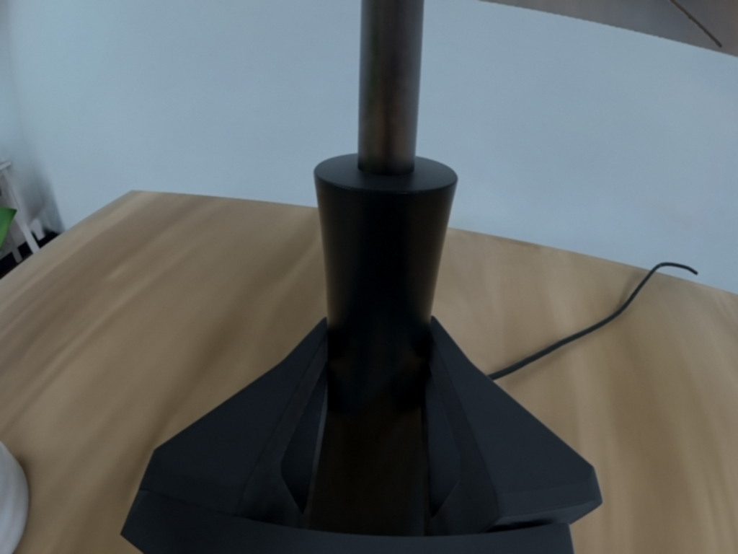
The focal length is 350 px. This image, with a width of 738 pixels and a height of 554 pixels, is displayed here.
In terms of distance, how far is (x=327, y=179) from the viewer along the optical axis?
2.78 inches

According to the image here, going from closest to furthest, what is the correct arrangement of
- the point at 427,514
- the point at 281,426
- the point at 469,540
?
the point at 469,540 < the point at 281,426 < the point at 427,514

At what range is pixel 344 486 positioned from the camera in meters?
0.110

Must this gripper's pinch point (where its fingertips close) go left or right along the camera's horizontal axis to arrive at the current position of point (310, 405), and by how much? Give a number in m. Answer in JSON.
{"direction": "left", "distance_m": 0.021}

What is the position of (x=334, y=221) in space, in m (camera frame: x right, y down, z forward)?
(-0.007, -0.012, 0.074)

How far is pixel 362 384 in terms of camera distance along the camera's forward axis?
3.85 inches

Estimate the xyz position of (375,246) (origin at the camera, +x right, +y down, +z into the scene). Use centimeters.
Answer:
(0.1, -0.6, 7.3)

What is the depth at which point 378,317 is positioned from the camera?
0.085 m

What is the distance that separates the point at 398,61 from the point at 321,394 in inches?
3.65

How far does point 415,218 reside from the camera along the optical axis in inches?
2.76

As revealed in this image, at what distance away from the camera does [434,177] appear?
0.245 ft

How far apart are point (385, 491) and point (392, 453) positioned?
0.058 feet

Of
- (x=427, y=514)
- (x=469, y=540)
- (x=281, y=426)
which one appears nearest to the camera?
(x=469, y=540)

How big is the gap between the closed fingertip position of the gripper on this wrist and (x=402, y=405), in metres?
0.027

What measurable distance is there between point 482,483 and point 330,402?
69 millimetres

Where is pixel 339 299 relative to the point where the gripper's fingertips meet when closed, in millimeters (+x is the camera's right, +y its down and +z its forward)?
(-10, -12, -31)

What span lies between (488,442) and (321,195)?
60mm

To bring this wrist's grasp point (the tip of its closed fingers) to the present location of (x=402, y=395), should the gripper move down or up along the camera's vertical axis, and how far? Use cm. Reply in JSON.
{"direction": "down", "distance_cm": 1.8}

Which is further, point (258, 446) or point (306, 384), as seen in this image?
point (306, 384)

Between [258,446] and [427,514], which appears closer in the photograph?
[258,446]

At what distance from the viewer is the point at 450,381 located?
7.1 centimetres

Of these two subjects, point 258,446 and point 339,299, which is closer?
point 258,446

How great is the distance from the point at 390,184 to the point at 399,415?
0.071 meters

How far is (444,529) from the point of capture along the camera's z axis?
64 millimetres

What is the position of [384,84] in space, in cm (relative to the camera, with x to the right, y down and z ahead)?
(0.3, -3.9, 6.3)

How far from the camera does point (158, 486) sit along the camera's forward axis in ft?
0.132

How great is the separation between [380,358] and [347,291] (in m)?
0.022
